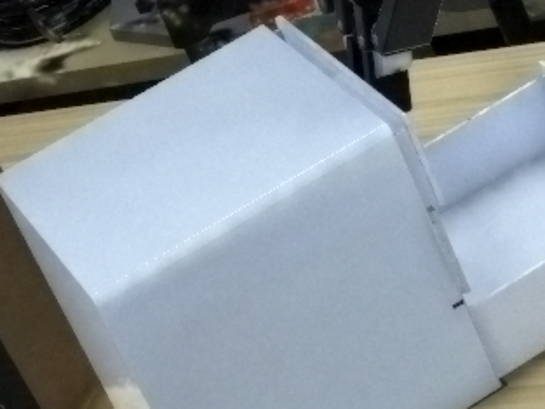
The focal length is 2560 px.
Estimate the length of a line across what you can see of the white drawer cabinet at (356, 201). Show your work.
True span ≈ 22.3 cm
Edges: (257, 27), (472, 406)
Span in the image = √((472 − 257)² + (406 − 27)²) = 436 px
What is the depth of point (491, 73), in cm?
153.8
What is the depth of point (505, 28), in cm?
163.2
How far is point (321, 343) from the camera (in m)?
1.213
